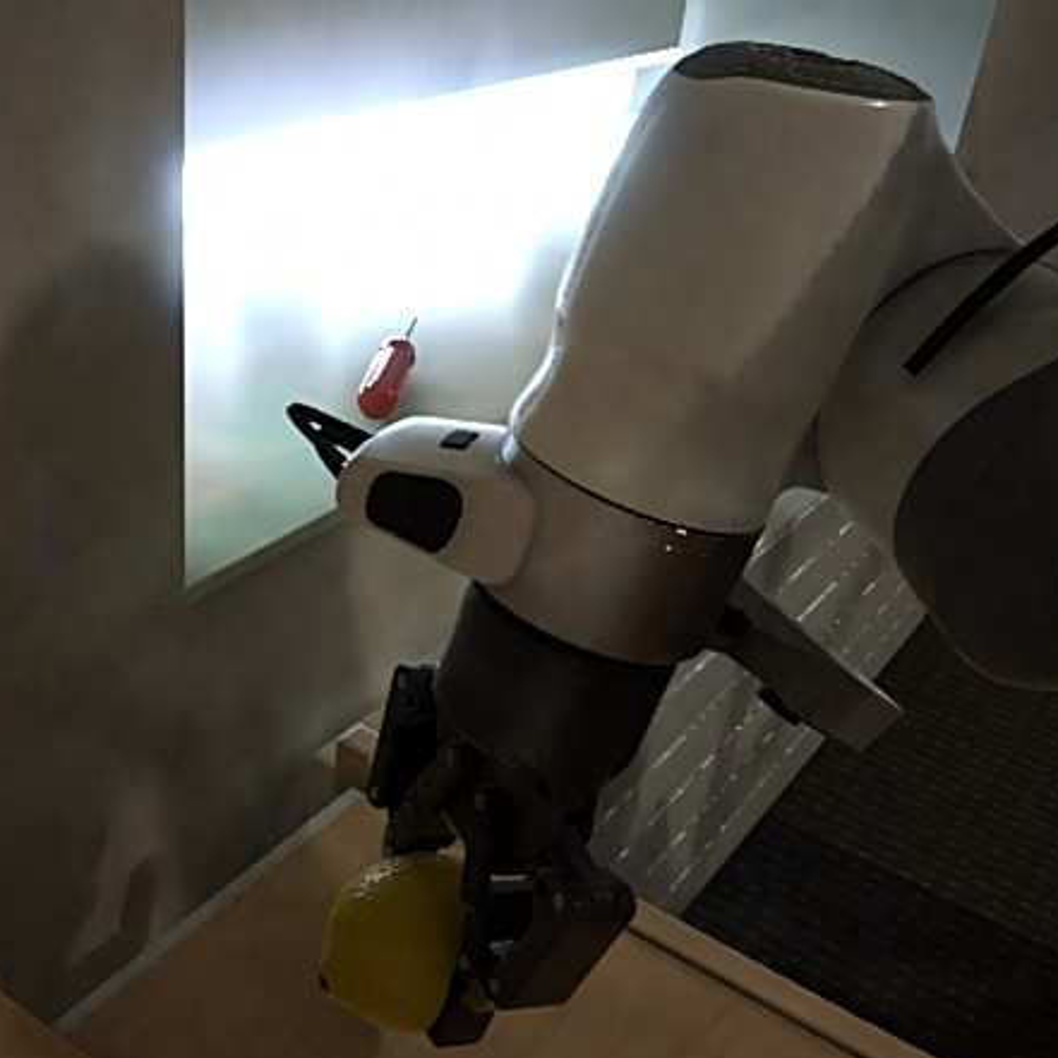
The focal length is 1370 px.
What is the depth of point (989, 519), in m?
0.34
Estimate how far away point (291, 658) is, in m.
0.84
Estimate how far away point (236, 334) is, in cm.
103.4
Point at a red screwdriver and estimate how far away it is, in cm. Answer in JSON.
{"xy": [389, 368], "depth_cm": 93.3}
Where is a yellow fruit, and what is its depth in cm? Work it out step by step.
Pixel: (409, 898)
Opposite edges: (376, 1026), (408, 854)
Size in pixels = √((408 − 376)² + (1026 − 854)²) = 175 px
Actual size ≈ 6.3 cm
Depth = focal length × actual size / size in pixels = 1370 × 6.3 / 175 = 49.3 cm
